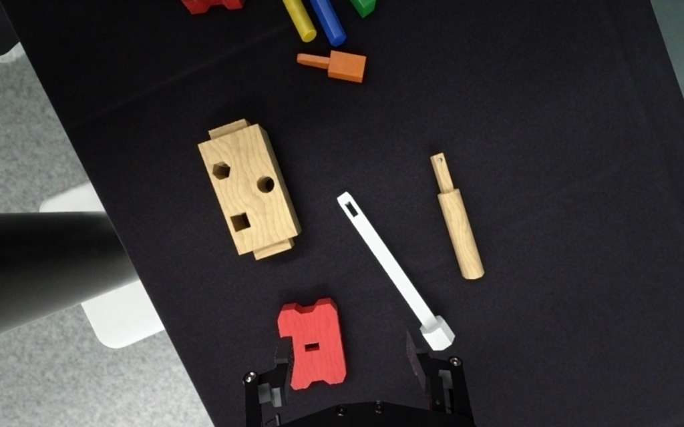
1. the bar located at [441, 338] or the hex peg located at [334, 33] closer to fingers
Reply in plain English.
It's the bar.
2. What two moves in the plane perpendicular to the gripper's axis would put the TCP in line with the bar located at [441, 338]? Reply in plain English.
Aligning the claw with the bar located at [441, 338] in the gripper's own frame takes 3.8 inches to the right and 2.4 inches down.
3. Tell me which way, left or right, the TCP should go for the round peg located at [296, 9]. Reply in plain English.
Should be left.
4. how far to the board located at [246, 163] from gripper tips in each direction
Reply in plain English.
Go 3.4 inches to the left, 4.2 inches up and 4.4 inches forward.
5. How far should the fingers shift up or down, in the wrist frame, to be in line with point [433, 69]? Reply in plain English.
7.8 inches up in the wrist view.
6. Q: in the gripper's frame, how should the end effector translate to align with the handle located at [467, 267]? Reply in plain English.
The move is 4.9 inches to the right and 0.1 inches up.
